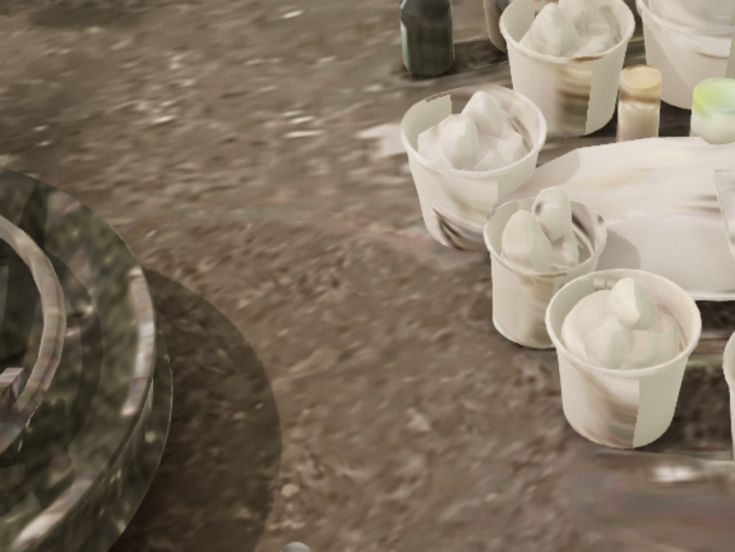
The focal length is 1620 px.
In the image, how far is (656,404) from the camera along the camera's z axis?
0.575 m

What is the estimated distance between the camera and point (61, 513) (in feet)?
1.703

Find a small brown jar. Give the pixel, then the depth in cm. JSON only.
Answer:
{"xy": [636, 106], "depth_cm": 69.6}

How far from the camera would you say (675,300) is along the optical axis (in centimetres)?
59.0

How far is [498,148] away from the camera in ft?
2.179

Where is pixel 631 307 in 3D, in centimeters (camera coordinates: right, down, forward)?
(9.3, 1.1, 57.5)

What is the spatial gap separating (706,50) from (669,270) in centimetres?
13.7

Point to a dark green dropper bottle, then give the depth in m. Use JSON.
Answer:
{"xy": [424, 42], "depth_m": 0.761}

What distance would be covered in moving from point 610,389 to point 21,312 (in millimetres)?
220

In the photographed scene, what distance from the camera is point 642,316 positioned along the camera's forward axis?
0.575m

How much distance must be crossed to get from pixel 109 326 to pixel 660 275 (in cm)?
20.9

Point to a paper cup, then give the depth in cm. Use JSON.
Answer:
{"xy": [532, 258], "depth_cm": 59.9}

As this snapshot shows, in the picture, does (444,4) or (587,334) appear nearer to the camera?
(587,334)

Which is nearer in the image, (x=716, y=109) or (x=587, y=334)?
(x=587, y=334)

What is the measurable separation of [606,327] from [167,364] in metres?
0.163

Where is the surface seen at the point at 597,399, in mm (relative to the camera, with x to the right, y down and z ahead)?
(82, 44, 576)

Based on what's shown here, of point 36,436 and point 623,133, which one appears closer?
point 36,436

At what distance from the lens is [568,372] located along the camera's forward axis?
22.78 inches

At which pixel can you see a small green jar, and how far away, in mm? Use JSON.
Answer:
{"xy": [733, 97], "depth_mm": 675}

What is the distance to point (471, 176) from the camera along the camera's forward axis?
64.4cm

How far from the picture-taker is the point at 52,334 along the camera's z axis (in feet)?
1.848
